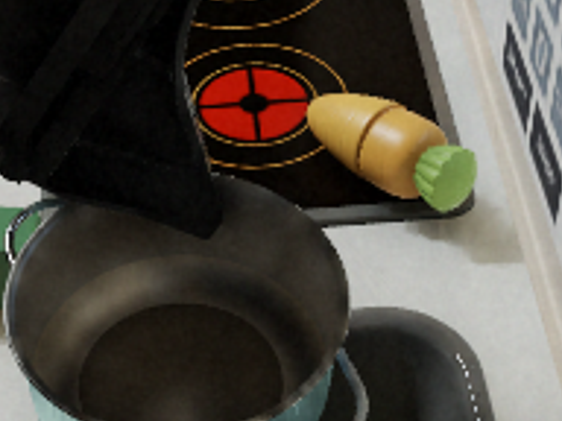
- the carrot at (338, 124)/the surface at (86, 115) farther from lens: the carrot at (338, 124)
- the pot at (159, 340) depth value: 60 centimeters
- d(the carrot at (338, 124), the pot at (159, 340)): 15 centimeters
- distance between the surface at (10, 314) and the surface at (80, 133): 7 centimeters
- deeper object, the surface at (461, 209) vs the surface at (10, 314): the surface at (461, 209)
- farther item, the surface at (349, 393) vs the surface at (542, 188): the surface at (349, 393)
- the surface at (80, 133) distance from lens: 54 centimeters
